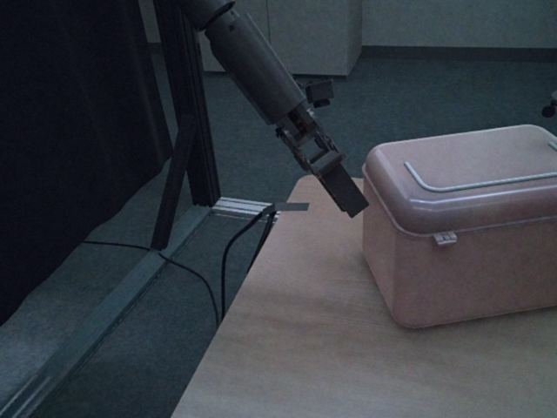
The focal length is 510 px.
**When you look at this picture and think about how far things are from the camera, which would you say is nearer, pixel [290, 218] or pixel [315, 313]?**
Pixel [315, 313]

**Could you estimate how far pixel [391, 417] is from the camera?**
45.1 centimetres

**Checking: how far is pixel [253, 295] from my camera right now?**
59.5 centimetres

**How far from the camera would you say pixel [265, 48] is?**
45.2 centimetres

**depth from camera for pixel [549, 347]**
50.1 centimetres

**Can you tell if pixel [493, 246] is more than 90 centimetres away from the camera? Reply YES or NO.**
NO

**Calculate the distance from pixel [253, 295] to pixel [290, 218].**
16.2 centimetres

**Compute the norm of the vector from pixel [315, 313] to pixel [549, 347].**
23.7 centimetres

